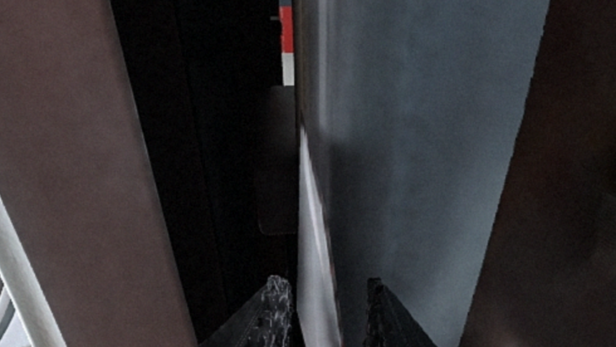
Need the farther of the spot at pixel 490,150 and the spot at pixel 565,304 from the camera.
spot at pixel 565,304
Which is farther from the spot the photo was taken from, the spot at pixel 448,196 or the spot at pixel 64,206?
spot at pixel 64,206
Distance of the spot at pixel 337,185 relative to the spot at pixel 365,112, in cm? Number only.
2.2
